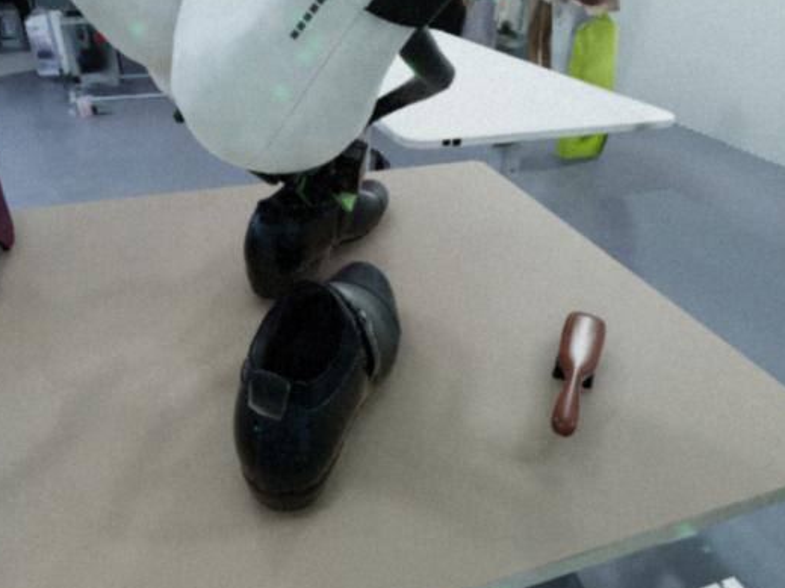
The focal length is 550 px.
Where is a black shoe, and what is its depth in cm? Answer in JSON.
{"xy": [331, 328], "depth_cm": 50.1}
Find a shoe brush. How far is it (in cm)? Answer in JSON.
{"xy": [572, 368], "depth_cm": 44.0}
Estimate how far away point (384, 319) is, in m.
0.480
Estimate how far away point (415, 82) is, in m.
0.337
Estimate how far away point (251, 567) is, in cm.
33.1
